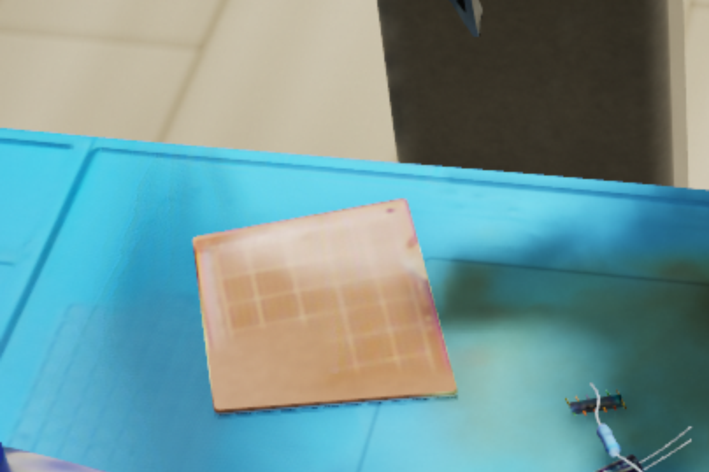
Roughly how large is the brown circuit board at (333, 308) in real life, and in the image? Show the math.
Actual size ~ 7.2 cm
Opposite edges: (203, 325), (433, 296)
Size in the image = sqrt((433 - 203)**2 + (325 - 296)**2) = 232 px
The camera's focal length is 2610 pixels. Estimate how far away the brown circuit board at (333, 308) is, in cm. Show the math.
Depth = focal length * actual size / size in the image = 2610 * 7.2 / 232 = 81.0 cm
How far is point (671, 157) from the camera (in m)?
1.11
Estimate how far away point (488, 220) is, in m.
0.85
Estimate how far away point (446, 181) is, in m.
0.86
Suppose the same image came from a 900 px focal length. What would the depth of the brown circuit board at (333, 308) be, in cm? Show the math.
Depth = focal length * actual size / size in the image = 900 * 7.2 / 232 = 27.9 cm
